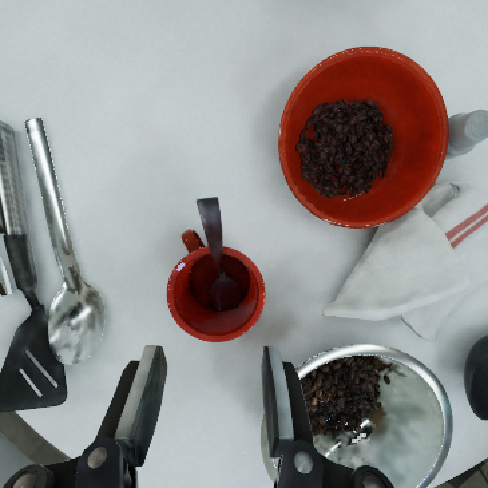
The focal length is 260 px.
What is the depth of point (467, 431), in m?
0.351
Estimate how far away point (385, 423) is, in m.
0.323
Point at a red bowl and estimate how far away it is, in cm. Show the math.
Position in the image: (358, 74)
Edge pixels: (278, 137), (448, 137)
Size in pixels = 448 - 278 = 170 px
Real size ≈ 16.4 cm
Depth = focal length · real size / size in pixels = 260 · 16.4 / 170 = 25.1 cm
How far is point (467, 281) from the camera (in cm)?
25.2
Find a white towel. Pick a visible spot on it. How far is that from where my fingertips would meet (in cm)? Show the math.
Where the fingertips would meet: at (213, 353), depth ≈ 12.0 cm
White towel: at (452, 234), depth ≈ 27.5 cm
Forward = object depth - fingertip depth = 27.5 - 12.0 = 15.5 cm
Right of the fingertips ≈ 24.3 cm
Down from the fingertips ≈ -8.0 cm
Straight-line distance = √(forward² + right² + down²) = √(15.5² + 24.3² + (-8.0)²) = 29.9 cm
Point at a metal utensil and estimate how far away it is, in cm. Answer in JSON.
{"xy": [223, 300], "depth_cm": 30.9}
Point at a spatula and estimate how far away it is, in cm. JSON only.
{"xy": [14, 221], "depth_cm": 28.1}
